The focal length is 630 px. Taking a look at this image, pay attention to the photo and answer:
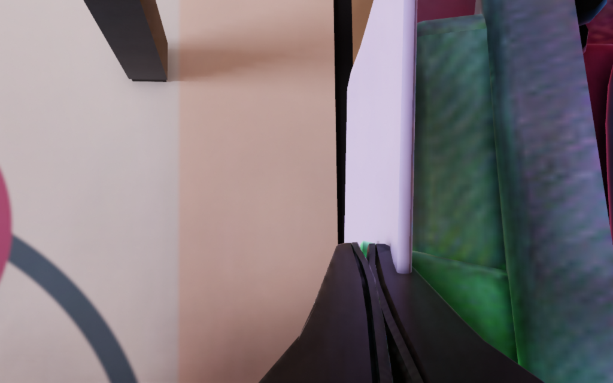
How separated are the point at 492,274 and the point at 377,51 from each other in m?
0.051

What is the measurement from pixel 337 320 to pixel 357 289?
10mm

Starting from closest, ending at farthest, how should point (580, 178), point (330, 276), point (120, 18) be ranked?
point (330, 276), point (580, 178), point (120, 18)

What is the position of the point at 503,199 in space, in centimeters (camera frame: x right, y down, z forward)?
(3.4, 0.1, 10.7)

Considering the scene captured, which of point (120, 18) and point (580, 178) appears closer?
point (580, 178)

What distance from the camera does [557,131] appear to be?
0.106 m

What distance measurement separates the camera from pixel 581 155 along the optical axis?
10.4 cm

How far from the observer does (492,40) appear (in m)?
0.114

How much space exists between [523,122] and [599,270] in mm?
27

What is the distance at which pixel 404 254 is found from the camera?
85mm

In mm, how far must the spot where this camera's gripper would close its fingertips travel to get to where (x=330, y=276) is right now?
18

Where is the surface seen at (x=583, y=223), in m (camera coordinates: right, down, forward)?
(0.045, 0.005, 0.101)

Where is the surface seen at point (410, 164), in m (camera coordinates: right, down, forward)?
(0.014, -0.004, 0.085)

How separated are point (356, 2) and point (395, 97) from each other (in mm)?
607

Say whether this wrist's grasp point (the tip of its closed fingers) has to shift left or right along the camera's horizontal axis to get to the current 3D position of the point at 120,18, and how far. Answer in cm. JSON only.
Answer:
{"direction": "left", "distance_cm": 15.9}

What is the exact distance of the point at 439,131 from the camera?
0.375ft

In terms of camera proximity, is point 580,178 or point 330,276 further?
point 580,178

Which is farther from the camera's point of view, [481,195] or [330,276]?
[481,195]

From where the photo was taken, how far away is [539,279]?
0.100m

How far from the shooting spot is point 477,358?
0.060 metres

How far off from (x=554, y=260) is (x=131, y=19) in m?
0.474

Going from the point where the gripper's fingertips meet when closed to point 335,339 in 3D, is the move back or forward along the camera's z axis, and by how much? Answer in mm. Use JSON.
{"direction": "back", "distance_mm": 36}

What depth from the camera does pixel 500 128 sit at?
0.360 ft

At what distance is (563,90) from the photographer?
108mm

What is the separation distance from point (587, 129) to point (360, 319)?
6.1 centimetres

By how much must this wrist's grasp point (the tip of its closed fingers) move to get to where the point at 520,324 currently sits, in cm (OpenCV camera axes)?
(2.6, 0.7, 0.2)

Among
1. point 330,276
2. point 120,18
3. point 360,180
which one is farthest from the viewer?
point 120,18
